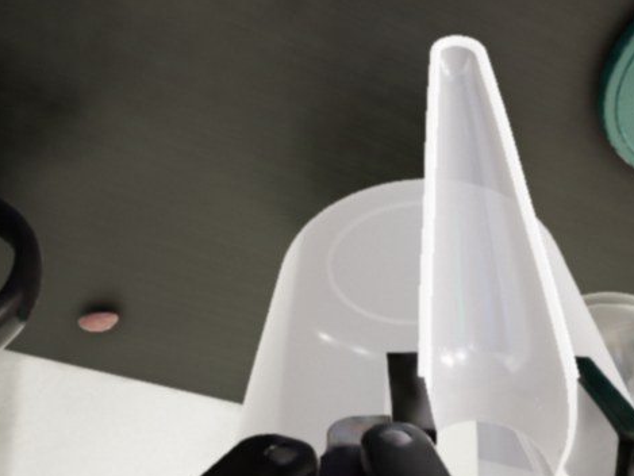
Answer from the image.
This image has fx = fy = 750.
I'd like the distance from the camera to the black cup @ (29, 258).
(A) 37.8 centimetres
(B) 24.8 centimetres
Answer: (B)
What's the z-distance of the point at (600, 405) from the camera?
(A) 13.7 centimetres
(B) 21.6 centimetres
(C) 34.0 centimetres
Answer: (A)
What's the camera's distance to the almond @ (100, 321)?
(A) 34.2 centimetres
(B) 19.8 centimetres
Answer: (A)
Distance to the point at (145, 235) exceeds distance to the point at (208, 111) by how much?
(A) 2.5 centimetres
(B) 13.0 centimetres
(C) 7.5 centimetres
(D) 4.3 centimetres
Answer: (D)
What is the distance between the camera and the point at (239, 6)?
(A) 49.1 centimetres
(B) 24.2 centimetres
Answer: (B)
